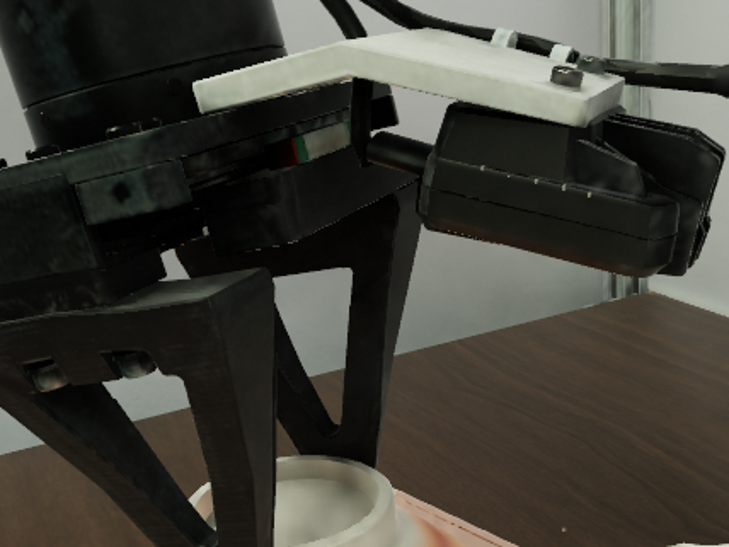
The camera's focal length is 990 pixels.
- Along the viewing direction, how far away is pixel (74, 0) in cm? Round it. Return JSON.
- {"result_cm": 19}
- Looking at this photo, is pixel (719, 130) or pixel (414, 508) farther from where the picture was taken? Return JSON.
- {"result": "pixel (719, 130)"}
- depth of pixel (586, 46) relative to pixel (99, 176), how much more
Answer in cm. Round it. Return JSON.
- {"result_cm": 69}
- When you look at this photo, can you tell me which of the two, pixel (28, 208) or pixel (220, 259), is positioned farther away from the camera that took it? Return JSON.
- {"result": "pixel (220, 259)"}
- Tell me the distance between pixel (74, 0) and pixel (28, 208). Answer in cm. Round it. Return JSON.
- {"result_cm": 4}
- how far apart pixel (586, 46) and pixel (414, 508)
Answer in cm. Round it. Return JSON.
- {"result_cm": 61}
